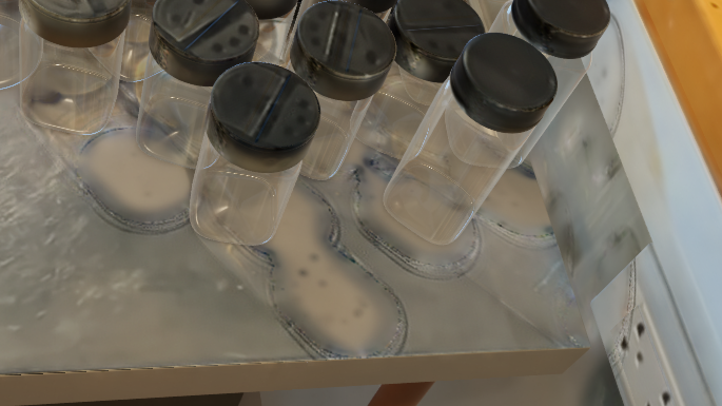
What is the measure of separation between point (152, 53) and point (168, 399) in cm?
74.6

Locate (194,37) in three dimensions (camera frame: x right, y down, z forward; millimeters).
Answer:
(-81, -80, 462)

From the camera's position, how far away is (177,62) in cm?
46.0

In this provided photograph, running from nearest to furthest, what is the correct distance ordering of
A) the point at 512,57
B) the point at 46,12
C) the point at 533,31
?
the point at 46,12 < the point at 512,57 < the point at 533,31

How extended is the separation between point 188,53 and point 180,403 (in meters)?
0.782

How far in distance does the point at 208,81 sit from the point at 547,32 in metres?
0.179

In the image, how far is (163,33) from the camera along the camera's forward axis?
0.457m

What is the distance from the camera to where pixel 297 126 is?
1.476ft

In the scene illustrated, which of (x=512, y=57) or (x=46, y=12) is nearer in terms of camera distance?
(x=46, y=12)

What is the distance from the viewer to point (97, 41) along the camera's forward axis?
463mm

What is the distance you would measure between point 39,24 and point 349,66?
5.93 inches

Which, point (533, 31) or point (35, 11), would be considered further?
point (533, 31)

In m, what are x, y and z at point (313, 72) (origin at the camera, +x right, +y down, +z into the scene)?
(-0.024, -0.066, 0.481)

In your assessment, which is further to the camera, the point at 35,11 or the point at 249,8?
the point at 249,8

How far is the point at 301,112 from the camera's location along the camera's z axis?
17.92 inches

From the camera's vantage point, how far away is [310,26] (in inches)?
19.19

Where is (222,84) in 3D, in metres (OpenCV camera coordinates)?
(-0.066, -0.056, 0.451)

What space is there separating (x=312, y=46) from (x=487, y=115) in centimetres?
9.5

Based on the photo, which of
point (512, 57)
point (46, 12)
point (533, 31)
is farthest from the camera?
point (533, 31)

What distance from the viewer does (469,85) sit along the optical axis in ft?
1.505

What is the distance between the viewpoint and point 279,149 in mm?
439

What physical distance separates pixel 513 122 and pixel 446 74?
6.6 cm

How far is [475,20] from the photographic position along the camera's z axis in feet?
1.730
